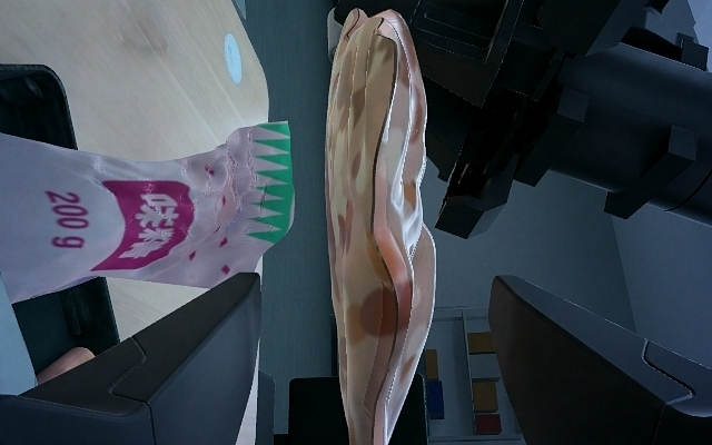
- the brown spotted packet seen at (x=371, y=79) camera depth: 8.8 cm
- camera depth of the point at (x=414, y=180): 11.0 cm
- distant one of the point at (x=250, y=82), the point at (x=584, y=75): The point at (x=250, y=82)
